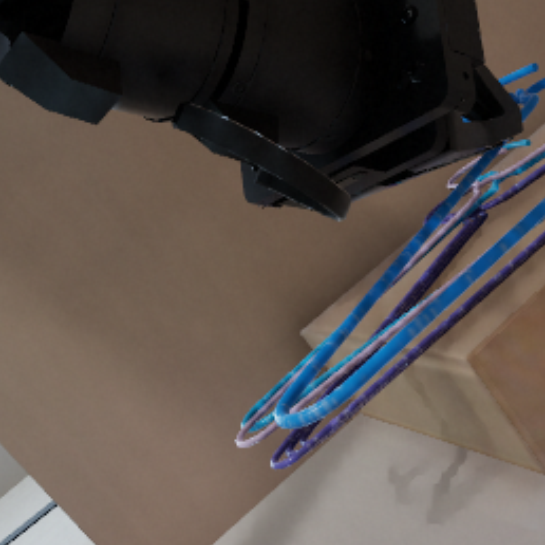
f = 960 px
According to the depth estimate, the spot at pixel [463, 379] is 45.9 cm from the camera.
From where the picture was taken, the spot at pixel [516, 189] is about 59.0 cm away.
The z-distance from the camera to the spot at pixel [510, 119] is 38.2 cm.
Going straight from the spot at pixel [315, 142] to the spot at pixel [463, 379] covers 18.6 cm.
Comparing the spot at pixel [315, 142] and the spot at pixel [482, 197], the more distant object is the spot at pixel [482, 197].
